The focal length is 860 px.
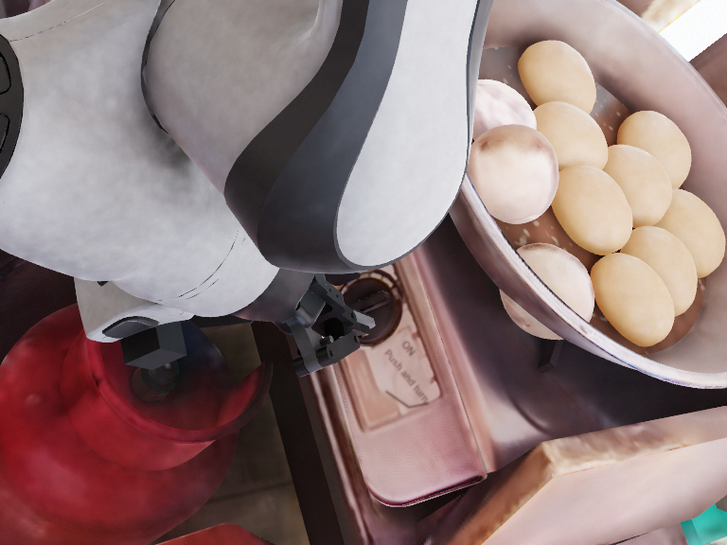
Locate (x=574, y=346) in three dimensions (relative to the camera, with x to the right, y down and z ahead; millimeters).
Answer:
(171, 60, 700)

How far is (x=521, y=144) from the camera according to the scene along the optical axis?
0.633 m

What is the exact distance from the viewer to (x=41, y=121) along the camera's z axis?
0.309m

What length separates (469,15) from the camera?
28.8cm

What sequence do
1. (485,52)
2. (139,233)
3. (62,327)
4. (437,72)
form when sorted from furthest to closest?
(62,327) > (485,52) > (139,233) > (437,72)

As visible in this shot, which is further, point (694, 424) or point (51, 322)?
point (51, 322)

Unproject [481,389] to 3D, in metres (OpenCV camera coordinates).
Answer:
(0.086, 0.085, 0.629)

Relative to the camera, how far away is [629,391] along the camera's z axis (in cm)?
71.0

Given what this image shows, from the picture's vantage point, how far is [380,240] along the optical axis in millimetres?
314

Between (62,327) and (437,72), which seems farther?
(62,327)

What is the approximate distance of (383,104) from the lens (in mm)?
283

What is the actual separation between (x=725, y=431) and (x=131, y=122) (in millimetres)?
479

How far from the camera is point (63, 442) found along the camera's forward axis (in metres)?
0.902

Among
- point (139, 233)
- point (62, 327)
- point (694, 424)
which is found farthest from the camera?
point (62, 327)

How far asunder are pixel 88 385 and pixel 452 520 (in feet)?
1.354

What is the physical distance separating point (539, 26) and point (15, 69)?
0.553 m

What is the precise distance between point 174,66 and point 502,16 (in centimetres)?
47.1

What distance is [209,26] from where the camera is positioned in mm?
317

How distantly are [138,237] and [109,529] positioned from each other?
673 mm

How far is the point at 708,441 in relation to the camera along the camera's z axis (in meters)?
0.603

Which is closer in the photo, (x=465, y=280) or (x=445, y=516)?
(x=445, y=516)

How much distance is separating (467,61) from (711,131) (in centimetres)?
57.5

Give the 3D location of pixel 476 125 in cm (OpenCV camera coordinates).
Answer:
(8.8, -11.4, 67.0)
